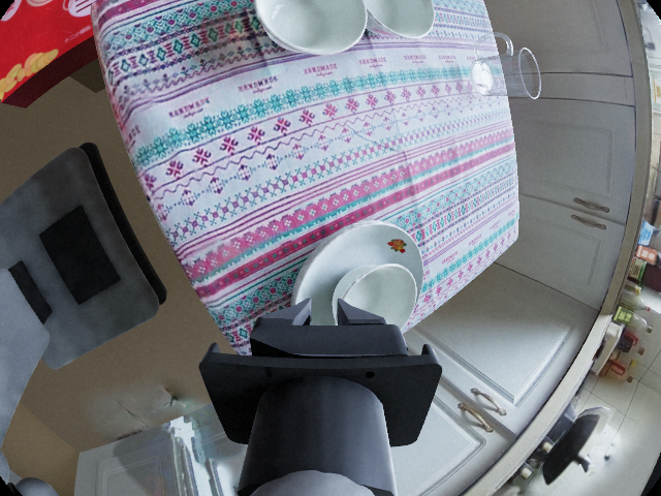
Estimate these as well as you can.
To point right at the surface at (336, 45), the image-frame shift for the gripper is up.
The along-axis distance from the fingertips to the surface at (334, 267) works out to 10.8 centimetres.
From the fingertips, the distance to the surface at (381, 289) comes to 15.0 centimetres.
The lateral shift required before the jaws line up with the surface at (336, 45) is 1.0 centimetres to the right.
Measured along the approach axis, the fingertips are short of the surface at (336, 45) by 7.5 centimetres.
